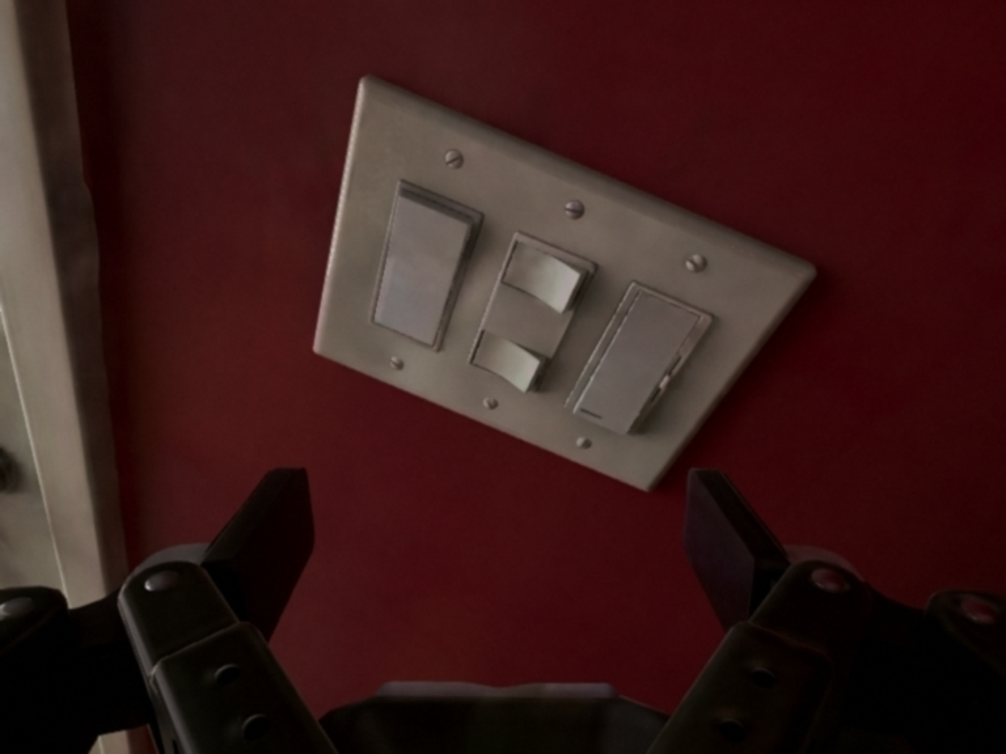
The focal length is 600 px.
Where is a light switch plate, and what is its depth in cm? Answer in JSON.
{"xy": [583, 214], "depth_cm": 20.8}
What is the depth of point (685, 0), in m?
0.174
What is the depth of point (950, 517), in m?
0.253
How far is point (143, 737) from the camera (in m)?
0.638
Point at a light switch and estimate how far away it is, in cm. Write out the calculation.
Pixel: (540, 274)
Endpoints: (509, 261), (576, 293)
Apparent span = sqrt((576 - 509)**2 + (293 - 261)**2) = 74 px
True span ~ 2.8 cm
Distance = focal length * true span / apparent span = 600 * 2.8 / 74 = 22.7 cm
